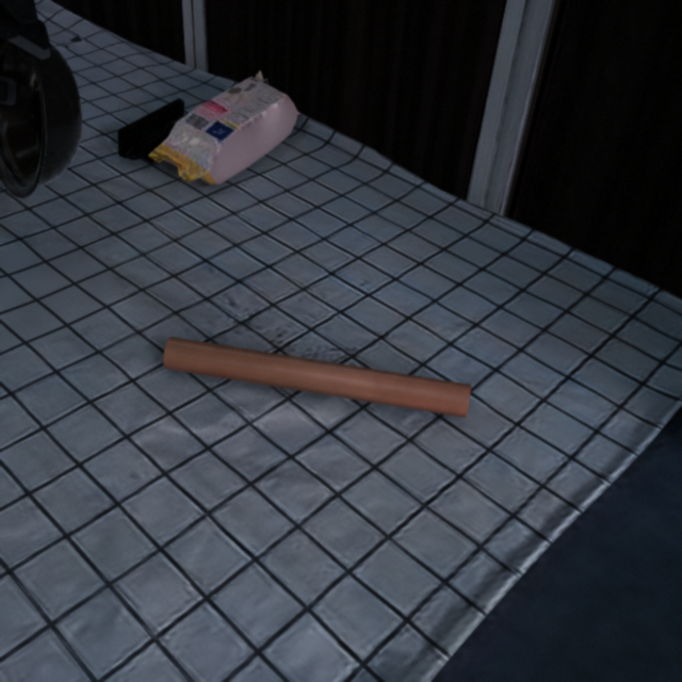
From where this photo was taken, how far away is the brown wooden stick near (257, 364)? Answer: Approx. 59 centimetres.
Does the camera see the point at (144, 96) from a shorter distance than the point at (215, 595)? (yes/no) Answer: No.
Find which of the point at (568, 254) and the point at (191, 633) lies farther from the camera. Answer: The point at (568, 254).
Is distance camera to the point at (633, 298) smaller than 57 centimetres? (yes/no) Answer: No.
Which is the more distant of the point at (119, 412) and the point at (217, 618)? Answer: The point at (119, 412).
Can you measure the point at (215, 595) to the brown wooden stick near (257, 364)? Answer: Approx. 19 centimetres.
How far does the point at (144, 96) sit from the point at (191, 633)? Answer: Approx. 77 centimetres.
